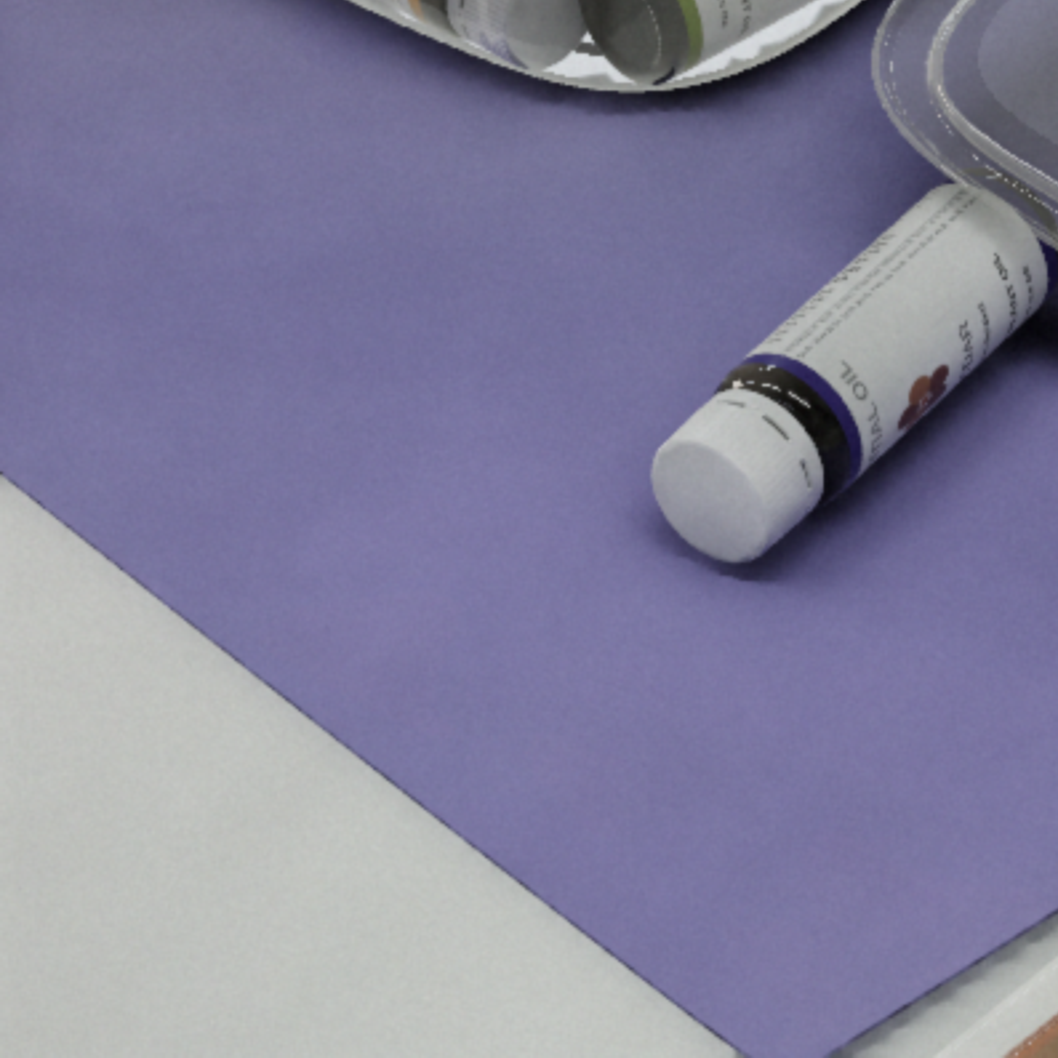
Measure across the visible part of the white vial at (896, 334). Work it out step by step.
Real size ≈ 2.4 cm
Edge pixels: (839, 272), (948, 392)
Size in the image = √((948 - 839)² + (392 - 272)²) = 162 px
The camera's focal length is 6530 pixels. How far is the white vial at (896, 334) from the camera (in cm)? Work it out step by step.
Distance = focal length × real size / size in the image = 6530 × 2.4 / 162 = 96.7 cm
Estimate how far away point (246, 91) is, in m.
1.051
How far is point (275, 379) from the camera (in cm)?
98.8
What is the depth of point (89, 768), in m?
0.919
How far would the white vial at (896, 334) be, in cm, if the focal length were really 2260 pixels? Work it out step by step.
Distance = focal length × real size / size in the image = 2260 × 2.4 / 162 = 33.5 cm
